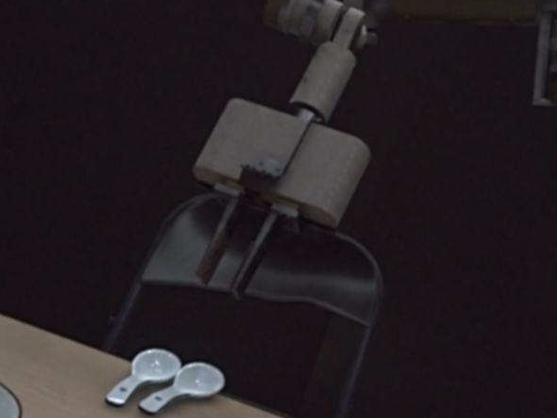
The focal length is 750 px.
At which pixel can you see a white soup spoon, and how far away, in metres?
(197, 380), 0.751 metres

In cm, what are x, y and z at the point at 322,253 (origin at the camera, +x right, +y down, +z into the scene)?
(8.2, 8.2, 139.3)

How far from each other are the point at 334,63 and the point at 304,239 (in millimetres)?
669

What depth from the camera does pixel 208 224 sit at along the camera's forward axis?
140.2cm

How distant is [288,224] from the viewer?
2.330 ft

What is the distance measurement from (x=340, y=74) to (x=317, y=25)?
0.062 meters

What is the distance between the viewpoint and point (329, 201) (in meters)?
0.690

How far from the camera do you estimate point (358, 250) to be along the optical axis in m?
1.384

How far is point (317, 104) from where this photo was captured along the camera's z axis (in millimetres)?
744

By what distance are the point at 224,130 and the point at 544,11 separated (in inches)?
21.34

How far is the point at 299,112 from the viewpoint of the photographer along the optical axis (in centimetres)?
74.2

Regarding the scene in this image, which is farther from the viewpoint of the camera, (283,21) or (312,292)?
(312,292)

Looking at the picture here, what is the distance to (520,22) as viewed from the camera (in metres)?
1.025

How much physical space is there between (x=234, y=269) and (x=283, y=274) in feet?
0.292

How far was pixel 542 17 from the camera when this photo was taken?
3.344 feet

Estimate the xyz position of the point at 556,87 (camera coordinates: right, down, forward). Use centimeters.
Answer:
(38.4, -16.8, 101.2)
